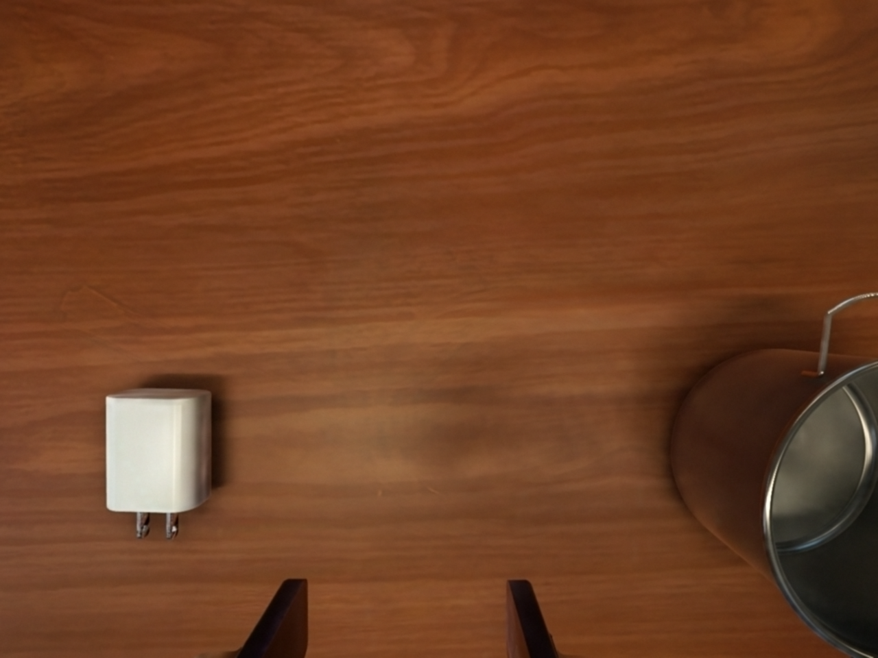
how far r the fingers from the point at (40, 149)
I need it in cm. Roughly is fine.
25 cm

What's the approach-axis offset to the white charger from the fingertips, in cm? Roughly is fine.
5 cm

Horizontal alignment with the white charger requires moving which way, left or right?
left

